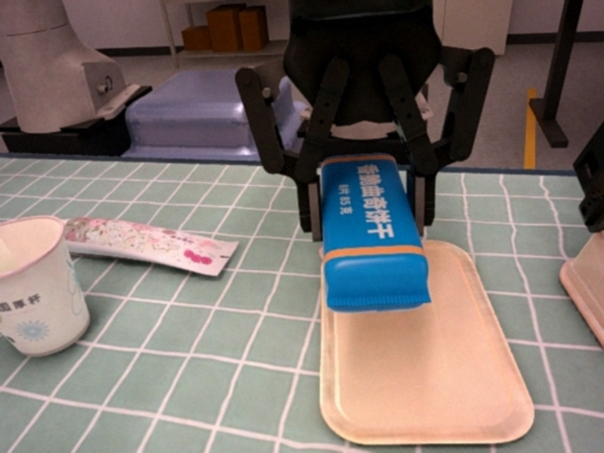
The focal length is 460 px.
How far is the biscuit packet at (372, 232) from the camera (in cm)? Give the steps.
Real size ≈ 5.1 cm
Edges: (322, 236), (417, 230)
Size in pixels = √((417 - 322)² + (236 - 230)²) = 95 px
Distance from the camera = focal length · real size / size in pixels = 460 · 5.1 / 95 = 24.7 cm
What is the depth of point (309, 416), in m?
0.276
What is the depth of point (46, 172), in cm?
59.5
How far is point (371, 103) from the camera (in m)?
0.248
